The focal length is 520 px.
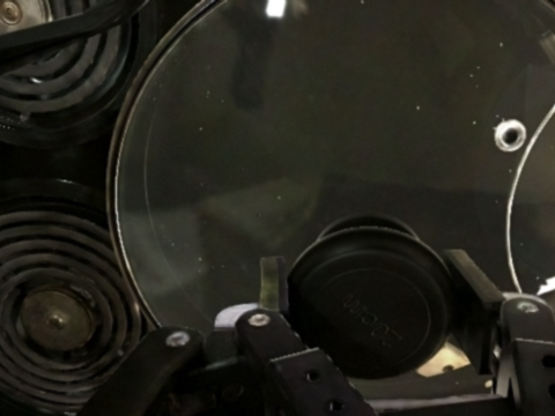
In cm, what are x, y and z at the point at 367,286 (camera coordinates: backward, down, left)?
(-14.2, 2.2, -2.5)

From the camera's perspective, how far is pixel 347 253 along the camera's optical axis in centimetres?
14.1

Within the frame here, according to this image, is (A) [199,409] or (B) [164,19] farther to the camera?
(B) [164,19]

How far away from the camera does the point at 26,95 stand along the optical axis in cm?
38.0

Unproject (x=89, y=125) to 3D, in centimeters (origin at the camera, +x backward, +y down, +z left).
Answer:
(-38.2, -6.0, 13.5)

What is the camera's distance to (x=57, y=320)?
1.429 ft

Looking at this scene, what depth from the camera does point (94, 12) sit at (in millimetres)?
101

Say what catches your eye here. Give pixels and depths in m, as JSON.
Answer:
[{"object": "stove burner", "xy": [90, 53], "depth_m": 0.352}]

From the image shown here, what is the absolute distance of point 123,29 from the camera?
15.26 inches

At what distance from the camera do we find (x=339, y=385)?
0.295ft

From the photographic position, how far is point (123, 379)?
102 mm

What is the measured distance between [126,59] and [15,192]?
5.40 inches

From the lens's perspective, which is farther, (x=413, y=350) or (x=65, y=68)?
(x=65, y=68)

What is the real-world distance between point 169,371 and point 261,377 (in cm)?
1.9

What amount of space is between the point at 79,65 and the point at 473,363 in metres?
0.318

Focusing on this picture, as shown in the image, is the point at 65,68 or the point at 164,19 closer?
the point at 164,19

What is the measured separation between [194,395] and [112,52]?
290mm

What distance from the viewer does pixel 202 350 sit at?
0.114m
